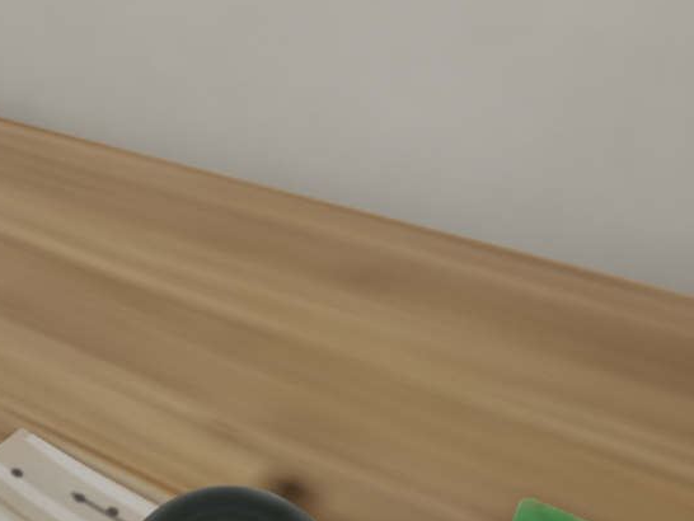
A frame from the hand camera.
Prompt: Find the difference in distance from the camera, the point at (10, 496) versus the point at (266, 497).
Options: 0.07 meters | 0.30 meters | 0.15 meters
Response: 0.30 meters

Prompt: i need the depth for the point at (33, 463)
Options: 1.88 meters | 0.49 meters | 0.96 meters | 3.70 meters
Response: 0.49 meters

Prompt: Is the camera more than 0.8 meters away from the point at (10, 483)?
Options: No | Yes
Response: No

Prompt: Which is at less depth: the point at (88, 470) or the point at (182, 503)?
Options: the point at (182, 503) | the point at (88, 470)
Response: the point at (182, 503)

